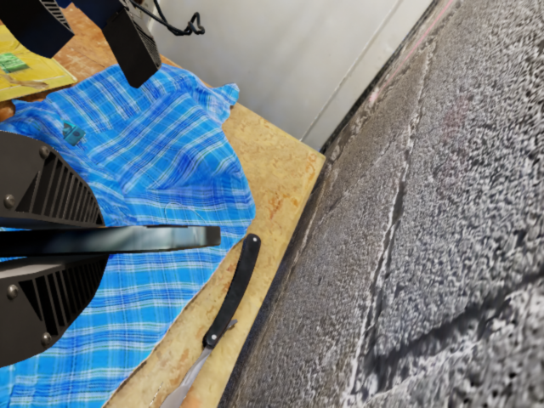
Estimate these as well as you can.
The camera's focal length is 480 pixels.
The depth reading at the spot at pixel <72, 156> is 45.6 centimeters.
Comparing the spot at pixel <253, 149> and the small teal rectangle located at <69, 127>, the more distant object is the spot at pixel <253, 149>.
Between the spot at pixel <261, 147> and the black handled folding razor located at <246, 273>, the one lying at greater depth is the spot at pixel <261, 147>.
